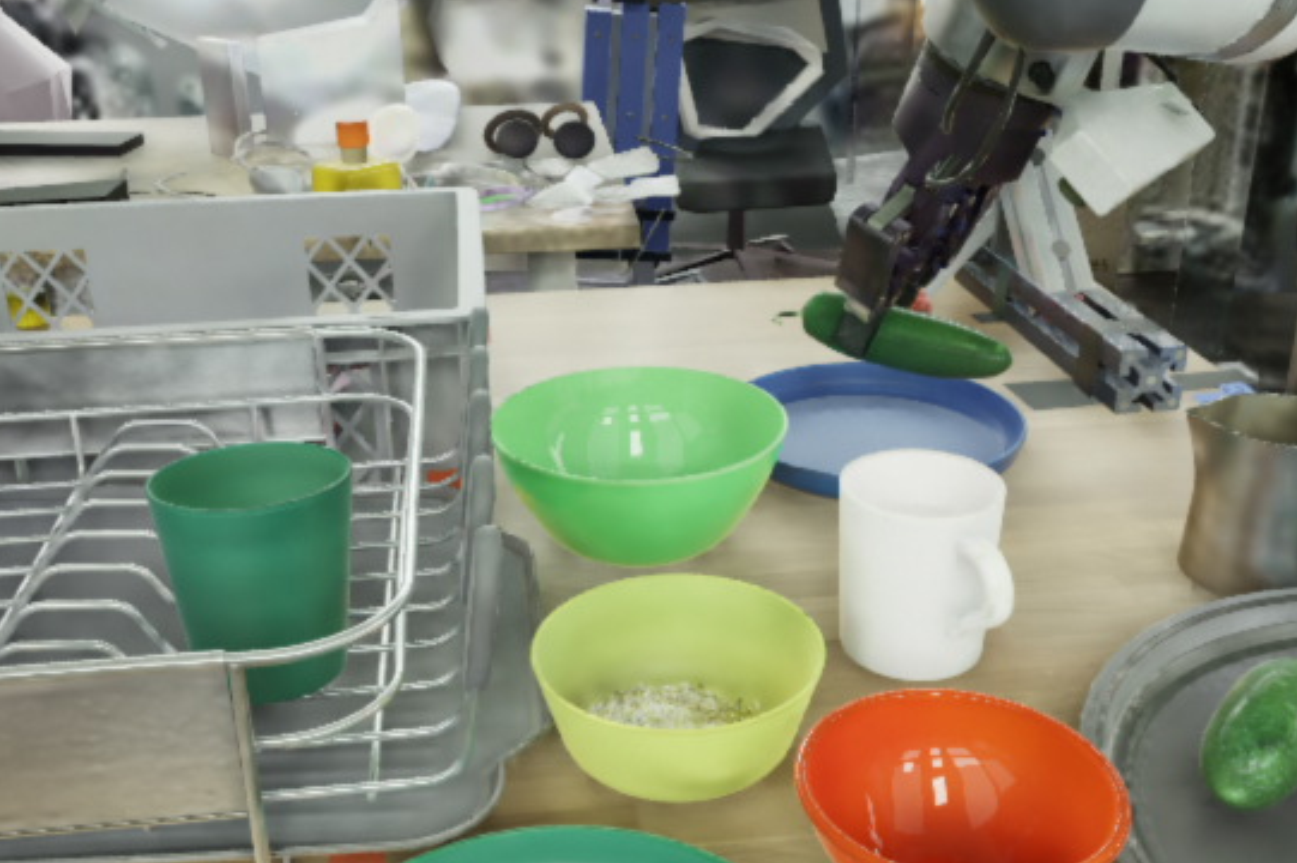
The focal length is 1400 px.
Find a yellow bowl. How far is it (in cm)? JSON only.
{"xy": [648, 643], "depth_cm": 62.6}
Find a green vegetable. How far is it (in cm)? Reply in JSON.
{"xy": [893, 344], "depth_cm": 79.0}
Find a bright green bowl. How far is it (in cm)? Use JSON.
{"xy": [648, 497], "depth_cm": 67.3}
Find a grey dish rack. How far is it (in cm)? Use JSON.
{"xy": [25, 773], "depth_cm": 44.7}
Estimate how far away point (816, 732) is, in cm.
50.7
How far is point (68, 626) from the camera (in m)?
0.62
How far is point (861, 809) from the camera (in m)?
0.52
